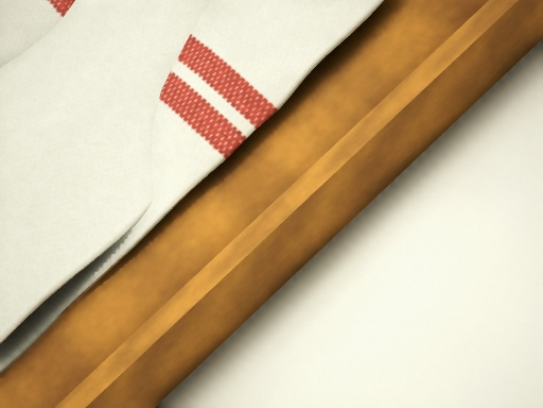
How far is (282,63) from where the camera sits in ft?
1.905

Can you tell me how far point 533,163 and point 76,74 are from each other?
16.2 centimetres

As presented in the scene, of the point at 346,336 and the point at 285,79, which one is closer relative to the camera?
the point at 346,336

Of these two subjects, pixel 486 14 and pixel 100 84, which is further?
pixel 100 84

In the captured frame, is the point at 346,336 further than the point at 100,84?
No

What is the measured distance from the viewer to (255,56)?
0.584 metres

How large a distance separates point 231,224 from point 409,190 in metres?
0.059

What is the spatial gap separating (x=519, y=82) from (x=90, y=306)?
0.517 ft

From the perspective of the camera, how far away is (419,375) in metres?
0.520

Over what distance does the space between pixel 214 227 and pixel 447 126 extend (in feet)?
0.271

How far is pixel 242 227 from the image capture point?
561 millimetres

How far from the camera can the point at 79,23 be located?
0.615 meters

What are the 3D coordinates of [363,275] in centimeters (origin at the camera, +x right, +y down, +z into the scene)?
(2.9, 2.3, 54.6)

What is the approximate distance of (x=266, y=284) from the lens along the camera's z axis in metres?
0.548

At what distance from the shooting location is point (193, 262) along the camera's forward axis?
0.559 metres

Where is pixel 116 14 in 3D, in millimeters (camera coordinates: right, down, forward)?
(-55, -66, 610)

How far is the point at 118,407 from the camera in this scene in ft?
1.743
